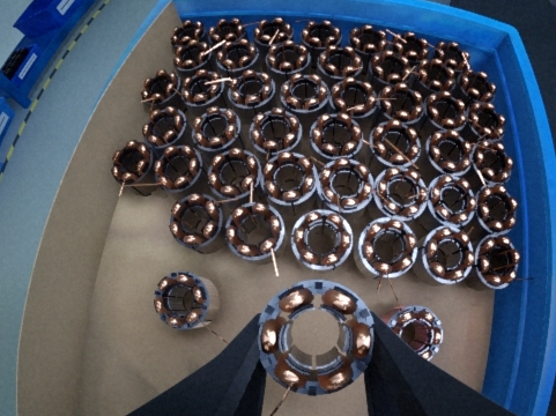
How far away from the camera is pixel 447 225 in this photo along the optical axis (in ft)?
0.58

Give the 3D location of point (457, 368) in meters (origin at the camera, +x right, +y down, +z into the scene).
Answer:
(0.126, 0.114, 0.170)

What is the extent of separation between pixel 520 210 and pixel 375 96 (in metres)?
0.14

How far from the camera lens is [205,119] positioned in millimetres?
214

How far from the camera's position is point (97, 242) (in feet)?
0.69

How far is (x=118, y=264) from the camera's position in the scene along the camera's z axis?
22.0cm

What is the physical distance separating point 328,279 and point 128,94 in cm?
21.2

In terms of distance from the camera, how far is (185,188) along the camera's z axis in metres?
0.20

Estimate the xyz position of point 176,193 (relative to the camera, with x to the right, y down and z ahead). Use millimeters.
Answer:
(-71, -10, 205)

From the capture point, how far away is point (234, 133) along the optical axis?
0.683ft

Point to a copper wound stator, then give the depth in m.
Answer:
(427, 349), 0.150 m

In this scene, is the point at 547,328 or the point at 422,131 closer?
the point at 547,328

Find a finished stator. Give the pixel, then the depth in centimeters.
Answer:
[361,186], 18.7 centimeters

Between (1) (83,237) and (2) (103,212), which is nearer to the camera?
(1) (83,237)

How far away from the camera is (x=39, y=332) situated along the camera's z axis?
149 millimetres

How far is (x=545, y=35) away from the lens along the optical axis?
0.36 meters

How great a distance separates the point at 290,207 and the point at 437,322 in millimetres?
118

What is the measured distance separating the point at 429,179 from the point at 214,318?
0.18m
